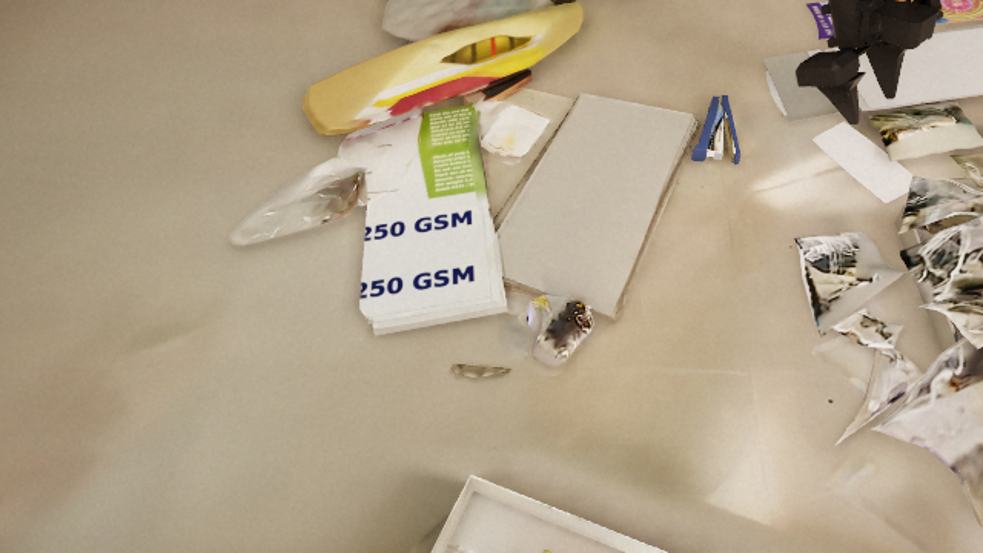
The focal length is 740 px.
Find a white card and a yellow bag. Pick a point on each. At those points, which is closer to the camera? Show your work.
White card: pixel (847, 139), depth ~ 98.2 cm
Yellow bag: pixel (493, 46), depth ~ 110.4 cm
Comparison: 98.2 < 110.4
Closer: white card
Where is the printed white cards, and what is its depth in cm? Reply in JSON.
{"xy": [423, 318], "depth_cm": 87.3}
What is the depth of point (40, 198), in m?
1.091
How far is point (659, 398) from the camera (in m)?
0.797
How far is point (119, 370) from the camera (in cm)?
89.6
